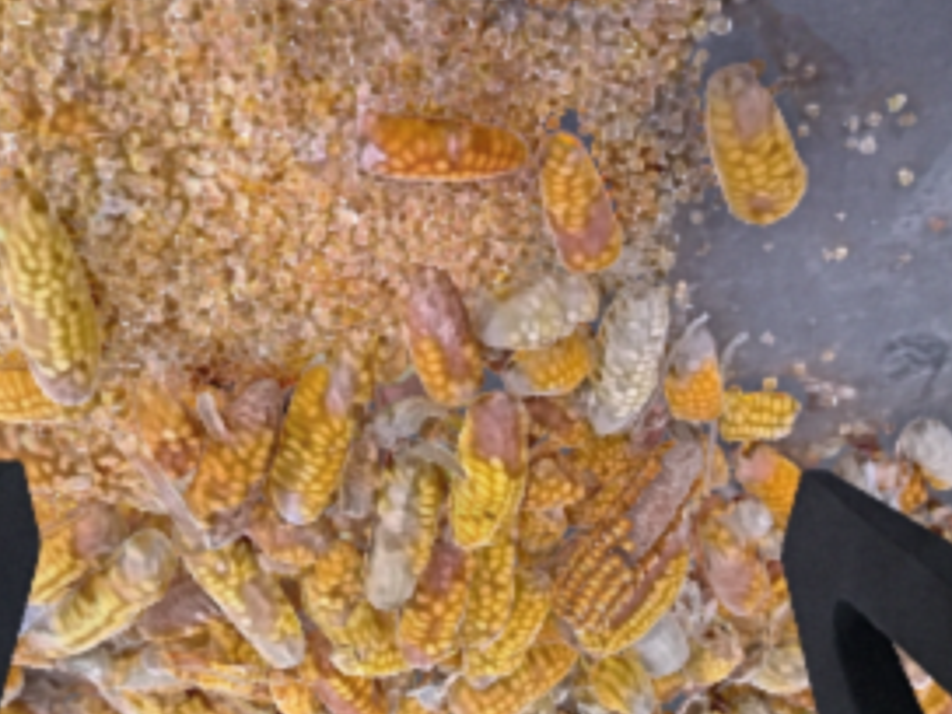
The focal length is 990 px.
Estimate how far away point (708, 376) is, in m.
0.52
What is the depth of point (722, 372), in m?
0.55
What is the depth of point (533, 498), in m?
0.52
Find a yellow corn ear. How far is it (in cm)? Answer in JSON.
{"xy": [761, 187], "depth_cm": 46.1}
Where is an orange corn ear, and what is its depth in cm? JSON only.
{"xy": [421, 138], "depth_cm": 44.5}
